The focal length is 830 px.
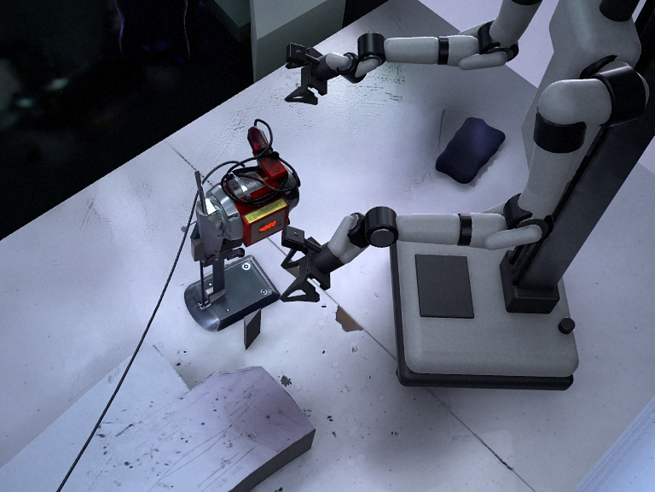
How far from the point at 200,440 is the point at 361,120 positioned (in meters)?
1.295

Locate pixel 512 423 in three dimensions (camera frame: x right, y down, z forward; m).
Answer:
(0.515, 0.493, 2.313)

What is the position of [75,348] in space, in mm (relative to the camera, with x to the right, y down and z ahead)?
(-699, 285, 2304)

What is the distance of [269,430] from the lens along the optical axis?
208.2 centimetres

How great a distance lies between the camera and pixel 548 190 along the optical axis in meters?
1.513

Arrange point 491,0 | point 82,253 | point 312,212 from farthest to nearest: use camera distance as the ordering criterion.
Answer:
point 491,0
point 312,212
point 82,253

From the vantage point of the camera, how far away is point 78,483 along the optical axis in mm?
1966

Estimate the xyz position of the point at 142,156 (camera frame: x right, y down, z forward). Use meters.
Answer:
(-0.601, -0.289, 2.688)

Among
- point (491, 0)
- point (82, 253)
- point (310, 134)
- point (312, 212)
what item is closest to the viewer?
point (82, 253)

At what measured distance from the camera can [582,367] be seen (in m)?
2.430

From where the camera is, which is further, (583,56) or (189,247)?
(189,247)

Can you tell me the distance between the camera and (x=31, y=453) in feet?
6.536

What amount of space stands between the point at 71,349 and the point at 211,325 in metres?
0.392

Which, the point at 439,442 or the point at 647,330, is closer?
the point at 439,442

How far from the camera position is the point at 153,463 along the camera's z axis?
2009 millimetres

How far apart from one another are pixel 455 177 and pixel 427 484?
3.362 ft

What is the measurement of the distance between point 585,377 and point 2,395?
1.630 metres

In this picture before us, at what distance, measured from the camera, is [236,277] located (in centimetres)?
245.9

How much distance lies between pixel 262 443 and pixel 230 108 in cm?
124.3

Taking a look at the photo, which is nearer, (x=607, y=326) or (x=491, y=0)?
(x=607, y=326)

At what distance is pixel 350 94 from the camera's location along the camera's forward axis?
2928mm

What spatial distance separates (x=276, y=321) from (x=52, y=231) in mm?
737

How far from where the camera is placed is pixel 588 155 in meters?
1.735
